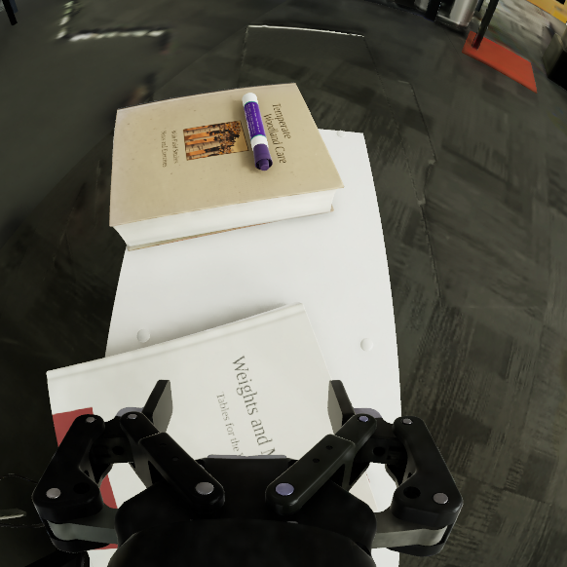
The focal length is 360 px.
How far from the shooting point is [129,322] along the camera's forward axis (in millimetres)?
335

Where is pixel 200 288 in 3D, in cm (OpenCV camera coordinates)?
(-8.5, 0.6, 35.8)

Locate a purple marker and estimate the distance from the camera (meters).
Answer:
(253, 110), 0.369 meters

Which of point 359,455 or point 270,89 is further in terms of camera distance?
point 270,89

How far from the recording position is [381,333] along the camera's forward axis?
0.36 meters

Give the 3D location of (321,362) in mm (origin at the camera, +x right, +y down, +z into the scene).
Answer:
(32, 67, 294)

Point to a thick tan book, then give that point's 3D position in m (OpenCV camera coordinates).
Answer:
[196, 140], at (-0.097, -0.160, 0.367)

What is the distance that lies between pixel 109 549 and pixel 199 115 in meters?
0.46

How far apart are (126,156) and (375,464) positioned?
0.41m

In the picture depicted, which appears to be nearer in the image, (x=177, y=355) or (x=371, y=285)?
(x=177, y=355)

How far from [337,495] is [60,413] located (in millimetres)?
260

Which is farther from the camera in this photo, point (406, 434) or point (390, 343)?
point (390, 343)

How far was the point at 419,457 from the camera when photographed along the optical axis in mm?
115

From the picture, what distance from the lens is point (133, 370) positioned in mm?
276

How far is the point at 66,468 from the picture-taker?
9.8 cm

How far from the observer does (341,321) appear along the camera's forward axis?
358 mm

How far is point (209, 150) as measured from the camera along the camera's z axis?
36.2cm

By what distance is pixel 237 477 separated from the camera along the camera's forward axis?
4.38 inches

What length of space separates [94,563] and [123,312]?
0.819 feet
